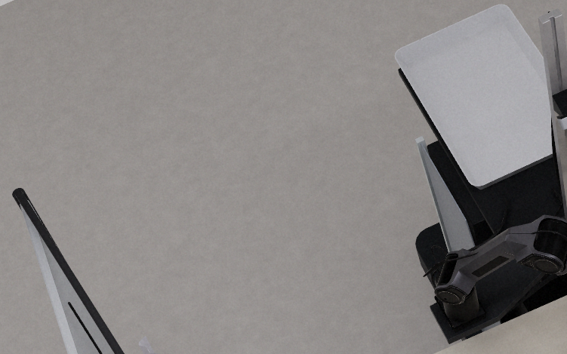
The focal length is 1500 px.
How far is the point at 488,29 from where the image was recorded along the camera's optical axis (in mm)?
3584

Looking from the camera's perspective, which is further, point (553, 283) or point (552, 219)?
point (553, 283)

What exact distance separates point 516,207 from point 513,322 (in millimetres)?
283

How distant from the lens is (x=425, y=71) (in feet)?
11.654

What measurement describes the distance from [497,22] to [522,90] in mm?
220

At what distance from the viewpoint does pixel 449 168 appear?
3398mm

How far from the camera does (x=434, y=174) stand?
343.5 centimetres

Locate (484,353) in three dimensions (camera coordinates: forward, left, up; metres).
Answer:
(3.094, -0.417, -0.367)

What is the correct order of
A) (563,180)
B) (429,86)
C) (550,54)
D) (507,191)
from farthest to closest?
(429,86)
(507,191)
(563,180)
(550,54)

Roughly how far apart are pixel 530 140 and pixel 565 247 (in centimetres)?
63.2

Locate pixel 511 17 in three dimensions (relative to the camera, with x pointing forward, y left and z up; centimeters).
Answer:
(354.8, -54.2, 37.9)

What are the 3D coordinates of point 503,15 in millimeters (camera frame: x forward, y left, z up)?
(3576, -528, 387)

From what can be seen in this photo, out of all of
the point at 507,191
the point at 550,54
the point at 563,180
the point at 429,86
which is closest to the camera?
the point at 550,54

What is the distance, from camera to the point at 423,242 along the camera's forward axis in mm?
4042

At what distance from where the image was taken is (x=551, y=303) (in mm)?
3132

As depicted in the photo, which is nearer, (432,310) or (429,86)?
(432,310)

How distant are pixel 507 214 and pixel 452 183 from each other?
166 mm

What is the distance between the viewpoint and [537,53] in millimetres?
3460

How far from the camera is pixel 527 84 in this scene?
3460 millimetres

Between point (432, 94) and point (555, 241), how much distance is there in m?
0.822

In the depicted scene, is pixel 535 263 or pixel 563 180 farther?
pixel 563 180

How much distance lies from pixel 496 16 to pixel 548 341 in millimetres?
882

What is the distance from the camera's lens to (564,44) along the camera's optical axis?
8.805ft
